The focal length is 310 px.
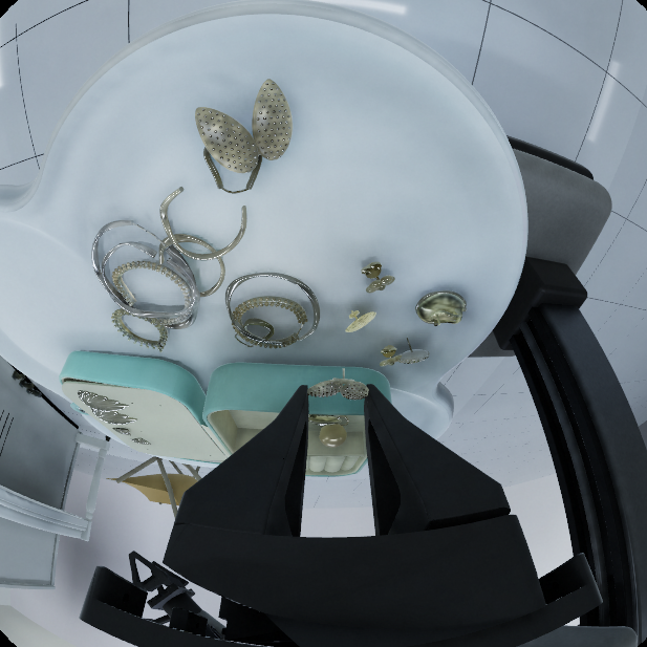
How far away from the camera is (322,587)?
39mm

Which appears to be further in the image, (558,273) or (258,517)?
(558,273)

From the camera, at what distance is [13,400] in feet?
3.29

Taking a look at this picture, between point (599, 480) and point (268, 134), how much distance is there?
44.2 cm

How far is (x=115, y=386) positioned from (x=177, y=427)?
0.06 metres

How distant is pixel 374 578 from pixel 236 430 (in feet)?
0.66

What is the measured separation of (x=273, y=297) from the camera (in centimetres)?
12.5

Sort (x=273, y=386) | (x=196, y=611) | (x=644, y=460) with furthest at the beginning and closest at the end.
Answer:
(x=196, y=611) > (x=644, y=460) > (x=273, y=386)

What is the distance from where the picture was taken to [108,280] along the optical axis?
11.2cm

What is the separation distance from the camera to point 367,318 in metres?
0.13

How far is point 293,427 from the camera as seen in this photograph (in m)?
0.09

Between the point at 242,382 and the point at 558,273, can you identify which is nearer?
the point at 242,382

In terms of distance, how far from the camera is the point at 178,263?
0.10 meters

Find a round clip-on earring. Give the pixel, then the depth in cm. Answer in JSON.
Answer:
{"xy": [441, 309], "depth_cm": 12.6}

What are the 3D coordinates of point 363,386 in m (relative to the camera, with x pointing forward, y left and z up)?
(0.111, -0.015, -0.023)

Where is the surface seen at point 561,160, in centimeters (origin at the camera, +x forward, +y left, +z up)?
(38.0, -42.3, 29.1)

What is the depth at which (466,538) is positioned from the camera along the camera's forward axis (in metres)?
0.04

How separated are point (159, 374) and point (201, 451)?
0.12 metres
